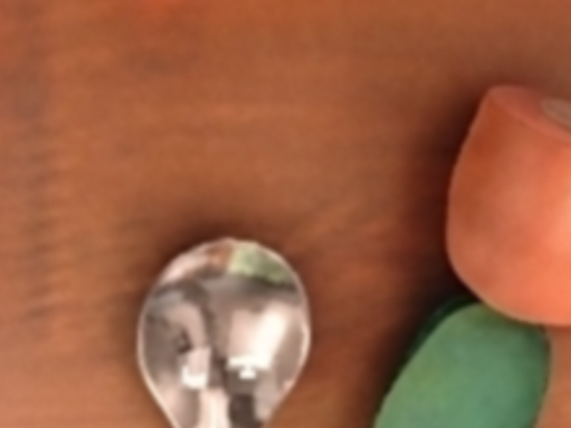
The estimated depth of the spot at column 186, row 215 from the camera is 20.3 centimeters.
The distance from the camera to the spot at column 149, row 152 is 19.9 centimeters.
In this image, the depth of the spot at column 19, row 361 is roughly 20.2 centimeters.
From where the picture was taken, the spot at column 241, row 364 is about 20.7 centimeters away.
